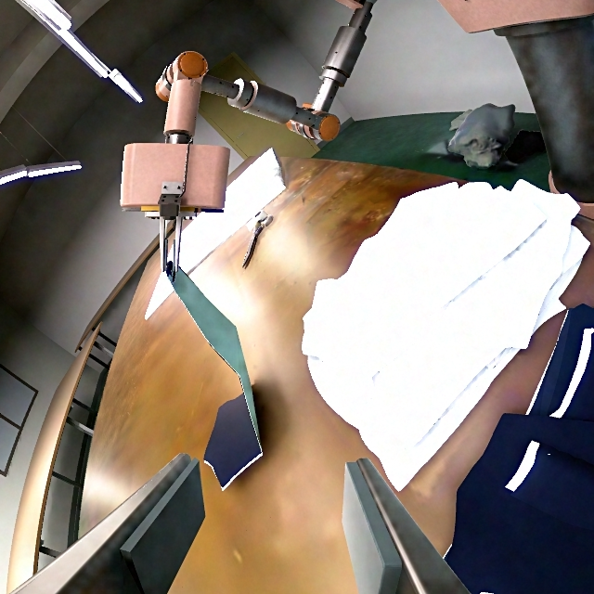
### How far is the spot at pixel (562, 101) from me, looking through this camera? Reply in plain English.
About 25.4 centimetres.

### Guess how far the spot at pixel (156, 455) is from the lens. Reply in plain English.
Looks like 66.4 centimetres.

### Between the spot at pixel (570, 392) and the spot at pixel (330, 121), which is nearer the lens? Reply in plain English.
The spot at pixel (570, 392) sits closer.

